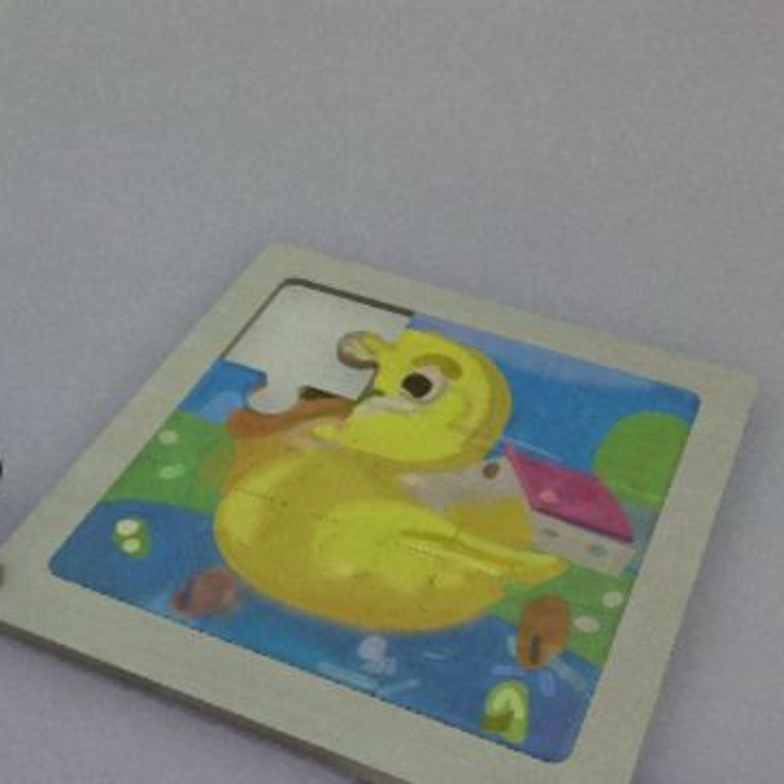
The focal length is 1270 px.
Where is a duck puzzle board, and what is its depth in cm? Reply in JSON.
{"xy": [301, 708], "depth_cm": 18.7}
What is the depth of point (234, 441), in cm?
22.9
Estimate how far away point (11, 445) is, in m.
0.233
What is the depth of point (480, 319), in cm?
25.7
